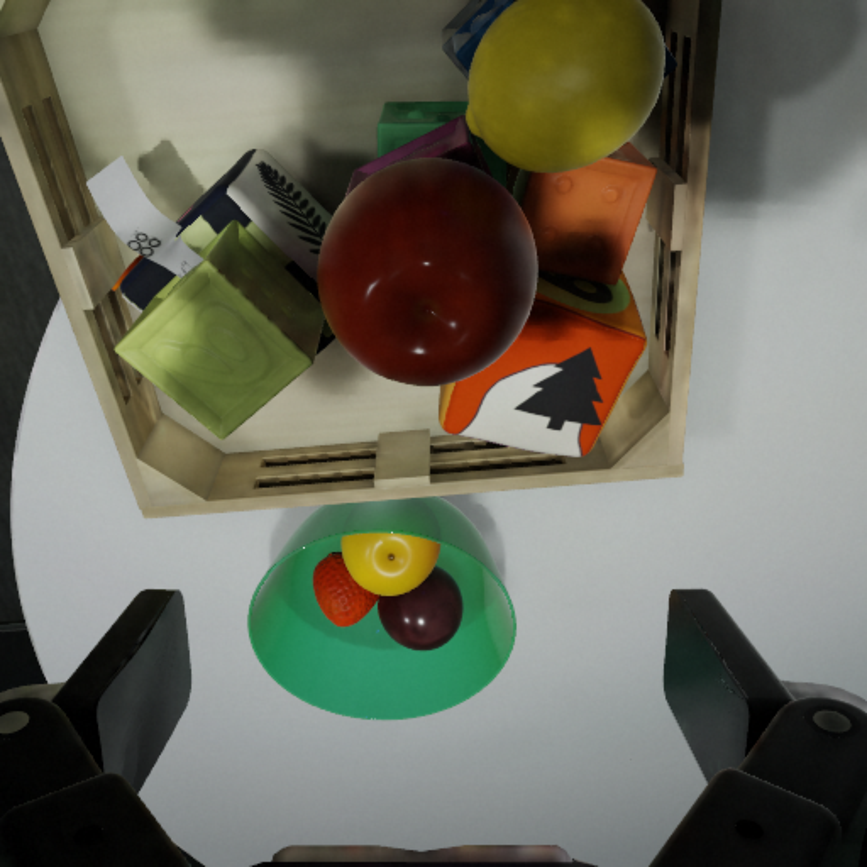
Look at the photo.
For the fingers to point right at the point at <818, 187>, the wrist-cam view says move up.
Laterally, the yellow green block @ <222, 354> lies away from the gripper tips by 8 centimetres to the left.
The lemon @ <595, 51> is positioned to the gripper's right.
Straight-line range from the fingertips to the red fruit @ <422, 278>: 12 centimetres.
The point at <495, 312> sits 25 centimetres from the camera.
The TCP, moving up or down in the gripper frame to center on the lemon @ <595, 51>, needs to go 12 centimetres up.
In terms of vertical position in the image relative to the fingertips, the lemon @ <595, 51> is further up.
